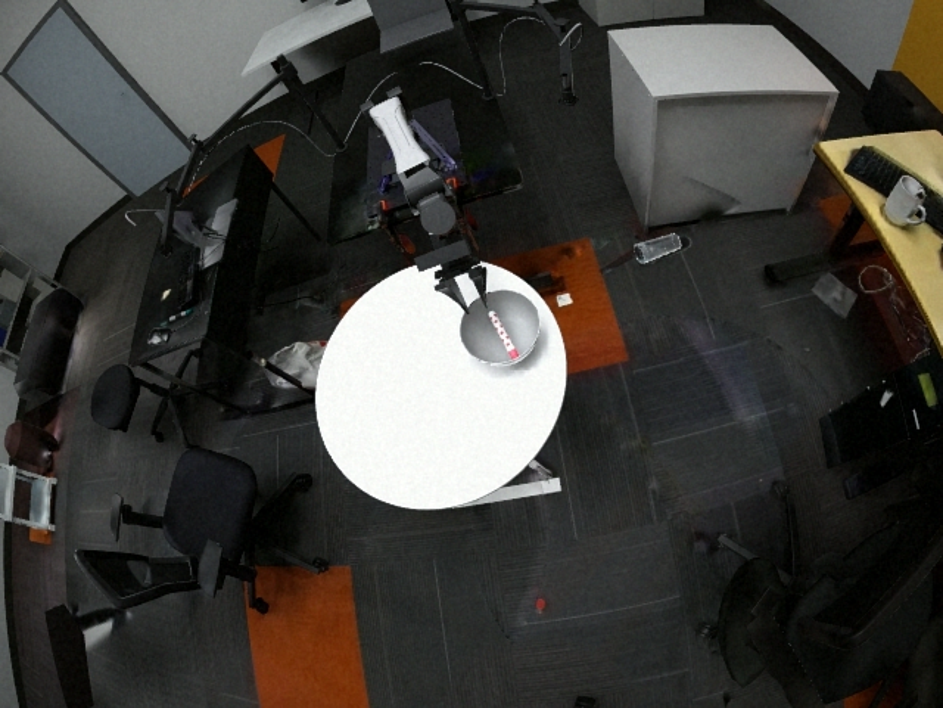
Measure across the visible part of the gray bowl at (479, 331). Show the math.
True size ≈ 17.2 cm
Opposite edges: (459, 327), (540, 327)
Size in pixels = 540 - 459 = 81 px
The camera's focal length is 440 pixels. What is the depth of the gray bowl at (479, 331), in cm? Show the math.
Distance = focal length · true size / size in pixels = 440 · 17.2 / 81 = 93.4 cm
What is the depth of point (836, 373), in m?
1.33
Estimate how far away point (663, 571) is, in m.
1.29
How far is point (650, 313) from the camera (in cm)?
165.4
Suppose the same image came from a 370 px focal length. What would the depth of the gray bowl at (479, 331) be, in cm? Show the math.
Distance = focal length · true size / size in pixels = 370 · 17.2 / 81 = 78.6 cm
